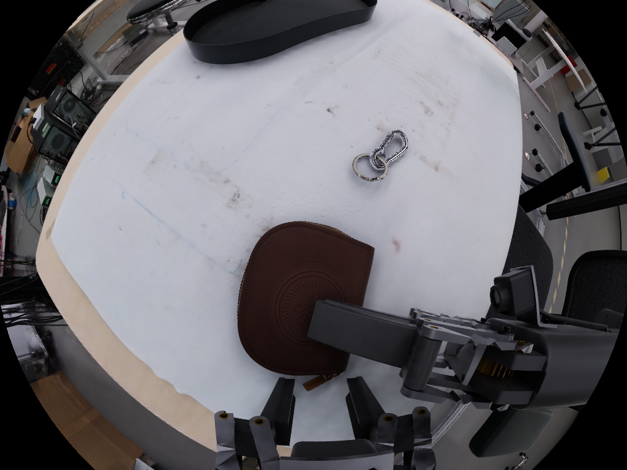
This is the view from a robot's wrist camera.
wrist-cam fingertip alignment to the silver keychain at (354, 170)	28 millimeters to the right / 175 millimeters up
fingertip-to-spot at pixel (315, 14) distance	436 millimeters
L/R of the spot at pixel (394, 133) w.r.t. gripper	Right
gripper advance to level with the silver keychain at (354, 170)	9 millimeters
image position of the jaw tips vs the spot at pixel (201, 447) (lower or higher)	Higher
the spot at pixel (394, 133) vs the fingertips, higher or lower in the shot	Higher
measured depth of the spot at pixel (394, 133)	178 millimeters
